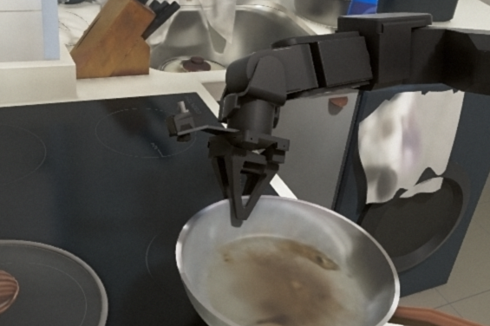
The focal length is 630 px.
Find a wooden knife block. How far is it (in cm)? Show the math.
Position in the image: (122, 49)
Edge pixels: (98, 77), (149, 7)
Span in pixels = sqrt((149 - 98)**2 + (77 - 7)**2) = 87 px
Physical span ~ 16.7 cm
Distance = focal length * physical span / span in pixels = 630 * 16.7 / 87 = 120.9 cm
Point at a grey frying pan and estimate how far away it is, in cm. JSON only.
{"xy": [272, 260], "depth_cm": 76.1}
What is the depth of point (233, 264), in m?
0.736
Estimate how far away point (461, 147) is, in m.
1.886
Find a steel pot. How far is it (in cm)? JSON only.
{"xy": [309, 3], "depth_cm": 167.2}
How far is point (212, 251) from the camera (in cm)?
74.6
